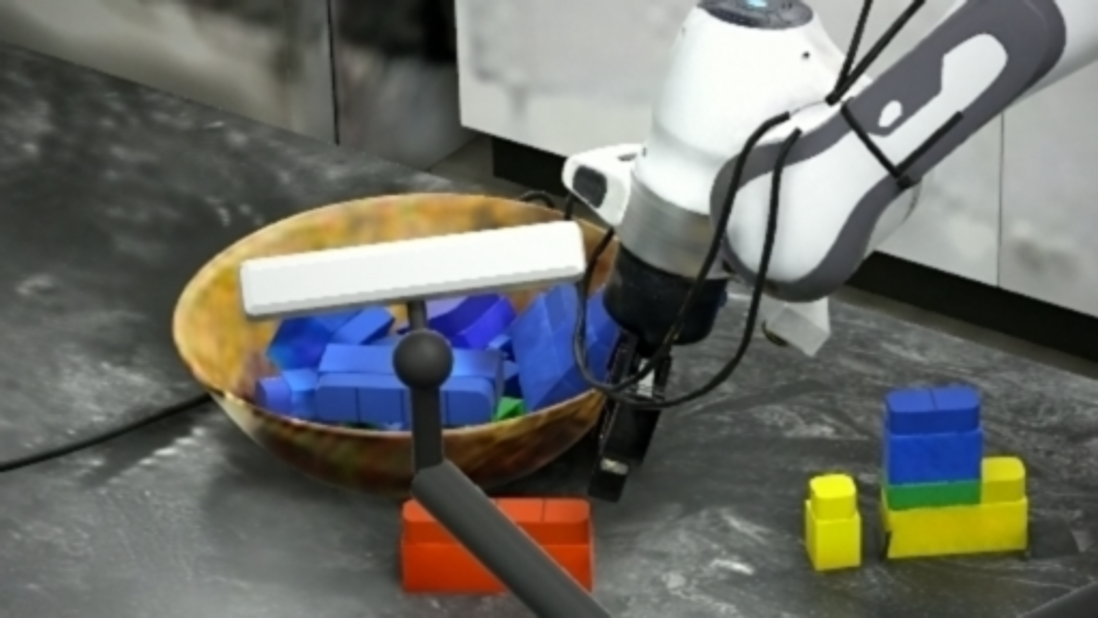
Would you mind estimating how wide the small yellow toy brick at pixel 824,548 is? 0.04 m.
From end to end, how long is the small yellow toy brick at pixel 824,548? 0.06 m.
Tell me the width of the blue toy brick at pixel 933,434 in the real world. 0.07 m.
